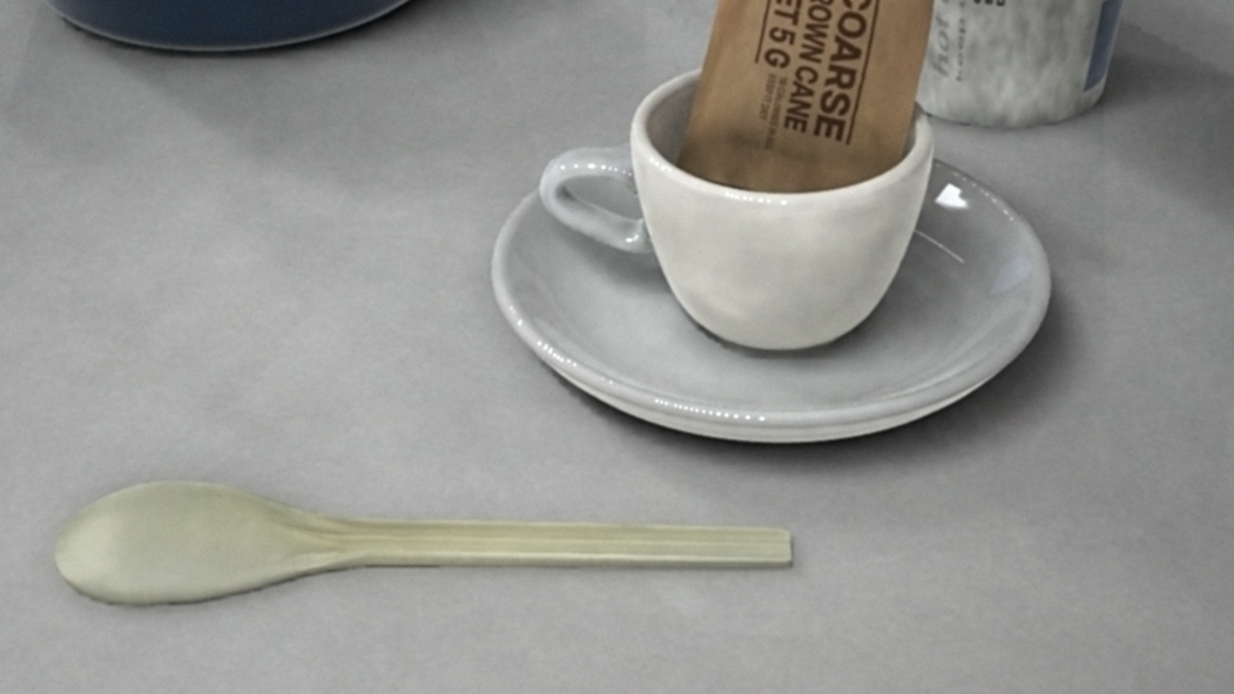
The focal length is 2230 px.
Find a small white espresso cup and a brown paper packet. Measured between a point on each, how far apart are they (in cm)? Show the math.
Small white espresso cup: pixel (725, 242), depth ≈ 45.1 cm
Brown paper packet: pixel (833, 66), depth ≈ 47.0 cm
Difference in the image plane ≈ 4.4 cm
Depth difference = 47.0 − 45.1 = 1.9 cm
Distance = √(difference in the image plane² + depth difference²) = √(4.4² + 1.9²) = 4.8 cm
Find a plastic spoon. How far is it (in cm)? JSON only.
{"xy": [179, 525], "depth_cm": 43.3}
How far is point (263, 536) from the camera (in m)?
0.435
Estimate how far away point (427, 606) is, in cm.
42.5
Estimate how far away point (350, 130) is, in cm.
59.3
